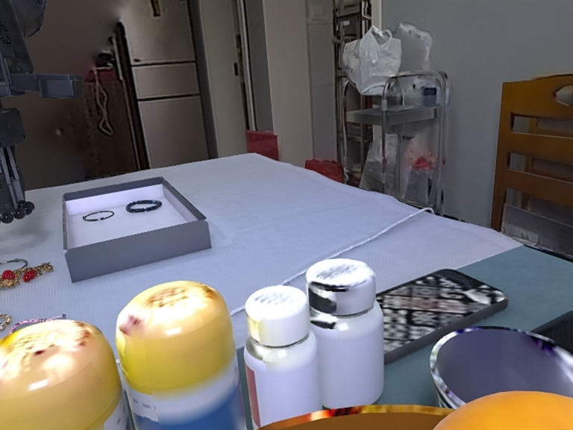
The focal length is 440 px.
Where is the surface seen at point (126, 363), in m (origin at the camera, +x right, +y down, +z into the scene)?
(-0.080, 0.074, 0.218)

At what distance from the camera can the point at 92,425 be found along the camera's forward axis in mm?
197

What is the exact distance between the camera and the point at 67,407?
0.187 meters

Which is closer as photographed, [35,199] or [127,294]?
[127,294]

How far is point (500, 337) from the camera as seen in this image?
241 mm

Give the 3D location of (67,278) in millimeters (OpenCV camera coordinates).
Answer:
(-272, 78, 541)

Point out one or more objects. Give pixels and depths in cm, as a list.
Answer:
- black large bead bracelet (21, 213): 56.2 cm
- shallow open box (148, 242): 55.3 cm
- dark blue bead bracelet (130, 210): 76.7 cm

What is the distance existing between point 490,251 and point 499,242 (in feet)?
0.106

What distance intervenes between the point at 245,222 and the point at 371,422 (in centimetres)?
52.9

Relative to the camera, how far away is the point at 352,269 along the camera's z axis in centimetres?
29.6

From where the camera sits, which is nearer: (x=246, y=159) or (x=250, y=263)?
(x=250, y=263)

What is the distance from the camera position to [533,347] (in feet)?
0.765

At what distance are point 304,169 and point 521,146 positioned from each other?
69.7 cm

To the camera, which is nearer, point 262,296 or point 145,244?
point 262,296

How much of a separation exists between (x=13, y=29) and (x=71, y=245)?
312mm

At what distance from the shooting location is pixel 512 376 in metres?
0.242

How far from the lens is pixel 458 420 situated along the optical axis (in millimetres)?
122

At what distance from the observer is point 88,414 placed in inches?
7.67
